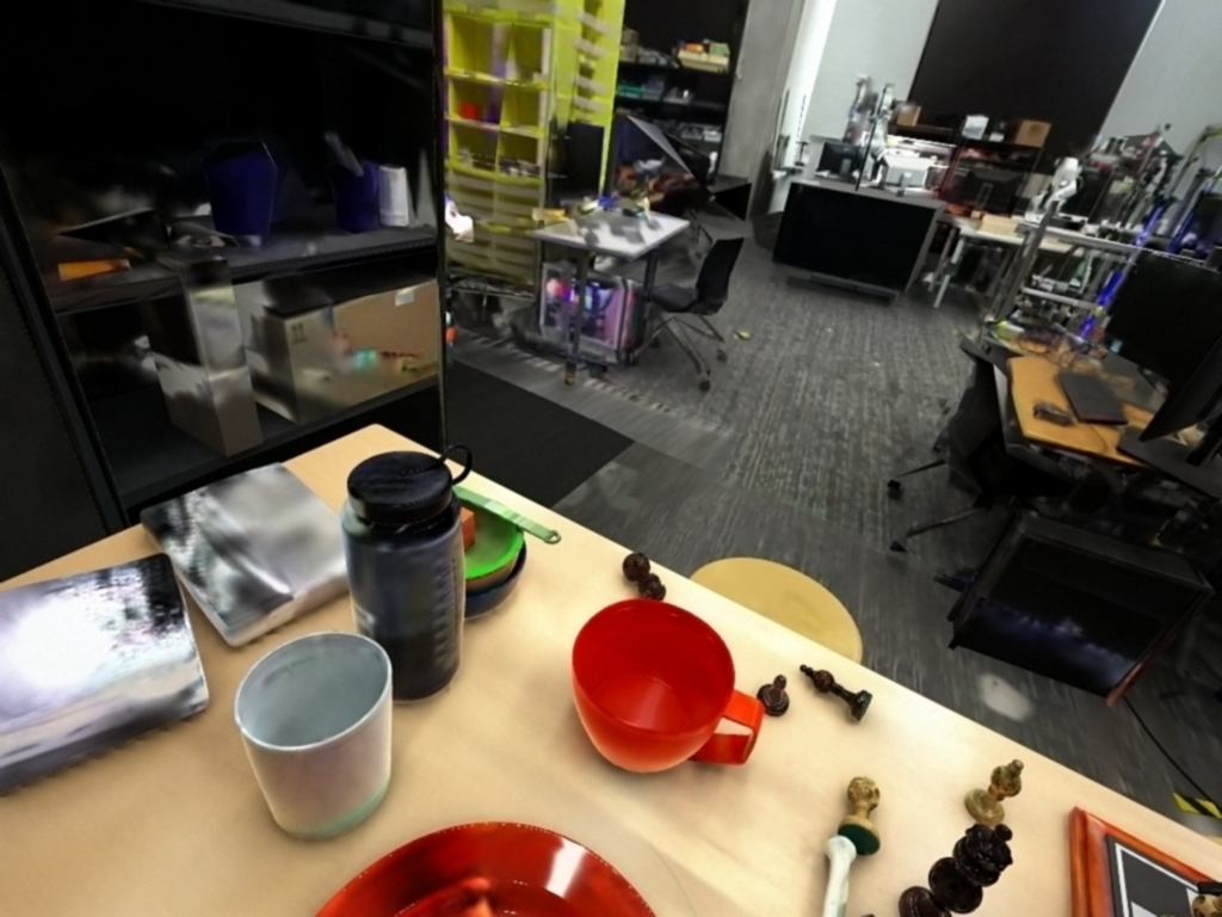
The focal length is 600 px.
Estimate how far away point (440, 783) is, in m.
0.473
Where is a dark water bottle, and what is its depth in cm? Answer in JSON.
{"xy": [392, 611], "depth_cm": 46.4}
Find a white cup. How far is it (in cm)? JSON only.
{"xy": [341, 708], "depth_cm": 47.7}
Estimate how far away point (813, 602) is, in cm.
116.8
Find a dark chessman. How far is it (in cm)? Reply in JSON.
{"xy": [853, 701], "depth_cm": 56.9}
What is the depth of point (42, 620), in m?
0.471
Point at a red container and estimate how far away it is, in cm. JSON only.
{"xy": [643, 721], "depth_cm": 54.2}
